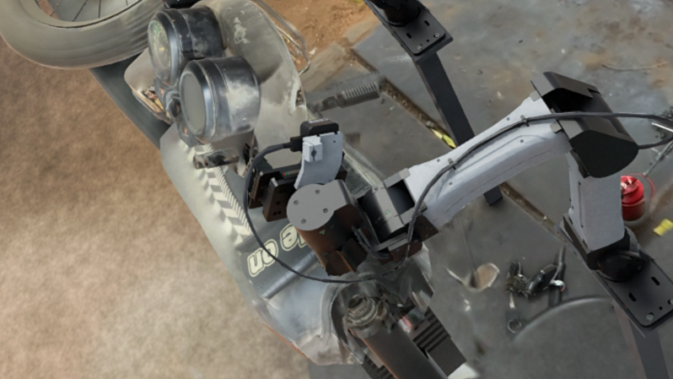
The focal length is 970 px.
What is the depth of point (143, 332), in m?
2.58
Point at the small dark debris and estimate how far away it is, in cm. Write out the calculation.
Pixel: (524, 286)
Edges: (507, 278), (564, 284)
Span in pixels = sqrt((564 - 507)^2 + (284 - 278)^2) = 57 px
Physical span ≈ 13.0 cm
Depth = focal length * physical span / span in pixels = 970 * 13.0 / 57 = 221.2 cm
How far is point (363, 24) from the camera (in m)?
2.86
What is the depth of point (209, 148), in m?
1.55
